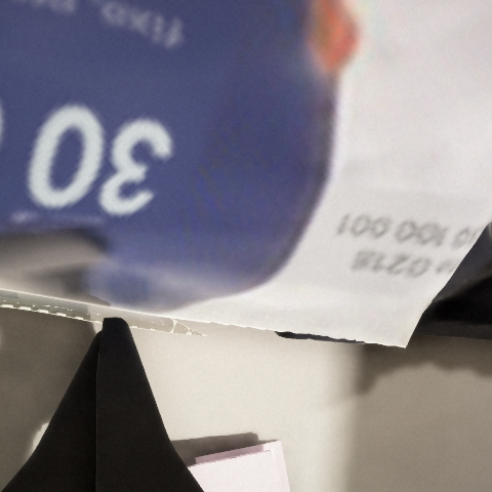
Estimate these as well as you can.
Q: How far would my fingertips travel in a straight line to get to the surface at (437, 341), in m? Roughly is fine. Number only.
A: 0.05
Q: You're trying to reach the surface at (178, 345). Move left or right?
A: right
